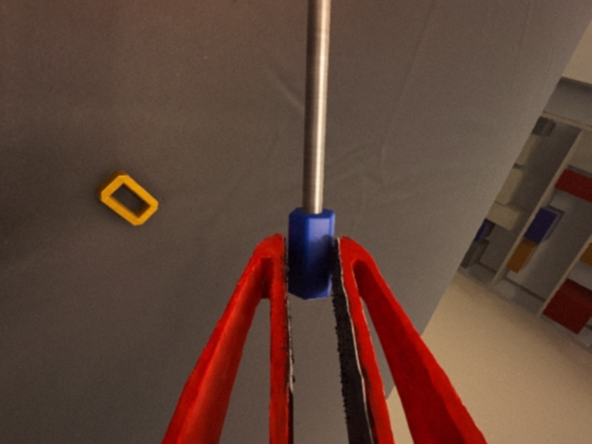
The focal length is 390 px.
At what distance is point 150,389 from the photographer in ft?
0.95

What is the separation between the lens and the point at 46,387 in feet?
0.73

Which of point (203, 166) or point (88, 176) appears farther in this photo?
point (203, 166)

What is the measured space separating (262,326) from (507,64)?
0.40 meters

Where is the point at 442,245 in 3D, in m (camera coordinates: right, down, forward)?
(0.233, 0.038, 0.624)

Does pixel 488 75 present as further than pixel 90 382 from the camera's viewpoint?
Yes

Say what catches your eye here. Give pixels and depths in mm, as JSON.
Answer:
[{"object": "rod", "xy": [316, 253], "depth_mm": 96}, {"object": "link", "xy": [104, 191], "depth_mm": 183}]

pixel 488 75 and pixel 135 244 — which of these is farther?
pixel 488 75

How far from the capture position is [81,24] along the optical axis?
0.15 meters

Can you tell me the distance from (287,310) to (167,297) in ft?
0.67

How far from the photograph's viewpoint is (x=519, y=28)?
0.42 meters

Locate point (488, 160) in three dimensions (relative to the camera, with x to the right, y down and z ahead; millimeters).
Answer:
(282, -90, 573)

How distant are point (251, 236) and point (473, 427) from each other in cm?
23.9

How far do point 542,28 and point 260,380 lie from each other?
0.52 meters

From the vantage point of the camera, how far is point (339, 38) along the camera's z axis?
9.74 inches

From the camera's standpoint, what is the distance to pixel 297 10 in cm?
21.5

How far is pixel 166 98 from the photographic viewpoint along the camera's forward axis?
0.19 m

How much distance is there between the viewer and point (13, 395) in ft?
0.69
